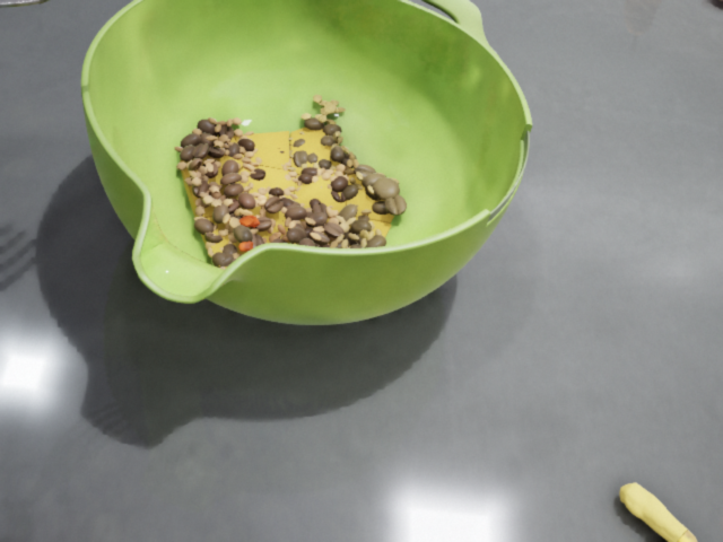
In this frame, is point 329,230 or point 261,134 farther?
point 261,134

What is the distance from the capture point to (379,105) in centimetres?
45.7

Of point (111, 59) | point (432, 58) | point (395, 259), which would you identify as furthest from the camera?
point (432, 58)

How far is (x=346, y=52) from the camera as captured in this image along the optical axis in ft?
1.481

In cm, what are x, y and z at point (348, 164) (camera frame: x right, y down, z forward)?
(-0.7, -5.4, 44.4)

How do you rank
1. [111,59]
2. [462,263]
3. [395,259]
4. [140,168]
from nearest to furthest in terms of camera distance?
[395,259] < [462,263] < [111,59] < [140,168]

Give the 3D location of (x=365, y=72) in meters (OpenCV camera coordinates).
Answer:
(0.002, -0.103, 0.454)

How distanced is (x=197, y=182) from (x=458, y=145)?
128mm

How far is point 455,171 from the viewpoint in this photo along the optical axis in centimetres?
43.0

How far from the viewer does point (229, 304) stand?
342mm

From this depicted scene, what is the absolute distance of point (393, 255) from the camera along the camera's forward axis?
31.2 cm

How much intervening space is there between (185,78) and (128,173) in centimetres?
13.2

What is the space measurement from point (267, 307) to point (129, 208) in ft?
0.208

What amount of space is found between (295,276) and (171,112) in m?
0.156

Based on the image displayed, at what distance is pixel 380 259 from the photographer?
1.020 ft

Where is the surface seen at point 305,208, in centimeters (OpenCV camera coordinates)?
(-2.8, -3.1, 43.3)

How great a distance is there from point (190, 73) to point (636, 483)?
0.279 meters

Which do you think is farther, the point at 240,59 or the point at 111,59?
the point at 240,59

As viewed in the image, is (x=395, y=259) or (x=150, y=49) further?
(x=150, y=49)

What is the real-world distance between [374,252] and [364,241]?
112 millimetres

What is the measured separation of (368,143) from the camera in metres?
0.459

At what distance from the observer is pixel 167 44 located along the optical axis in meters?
0.414

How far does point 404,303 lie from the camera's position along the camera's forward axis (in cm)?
35.2
